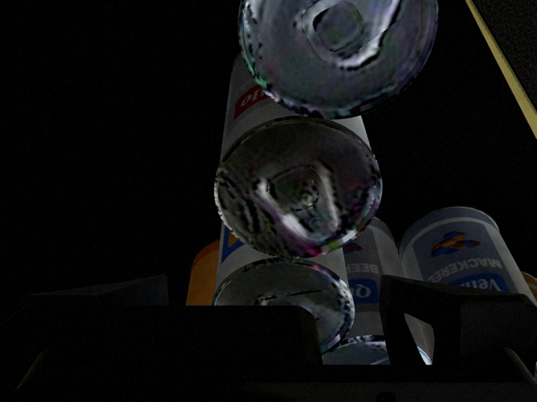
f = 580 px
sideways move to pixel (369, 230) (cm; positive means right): 4.7
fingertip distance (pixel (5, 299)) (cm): 18.7
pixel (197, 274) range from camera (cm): 29.2
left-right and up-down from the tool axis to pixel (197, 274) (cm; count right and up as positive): -3.7, -2.7
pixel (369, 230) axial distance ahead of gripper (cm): 7.1
